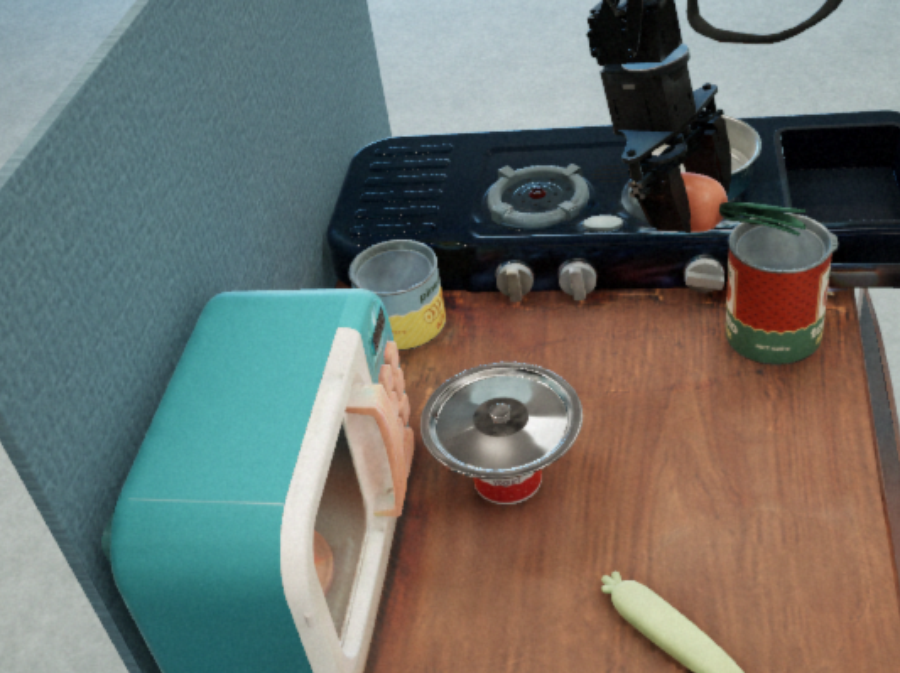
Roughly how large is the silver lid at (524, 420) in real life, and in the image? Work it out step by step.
Actual span ≈ 9.9 cm
Edges: (420, 420), (582, 420)
Span in the image = 582 - 420 = 162 px
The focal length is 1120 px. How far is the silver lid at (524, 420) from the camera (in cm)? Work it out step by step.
Distance from the camera = focal length * actual span / span in the image = 1120 * 9.9 / 162 = 68.4 cm
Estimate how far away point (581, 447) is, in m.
0.738
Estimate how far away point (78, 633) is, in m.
1.551
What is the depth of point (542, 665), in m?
0.620
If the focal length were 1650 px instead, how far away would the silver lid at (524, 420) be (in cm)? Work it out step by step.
Distance from the camera = focal length * actual span / span in the image = 1650 * 9.9 / 162 = 100.8 cm
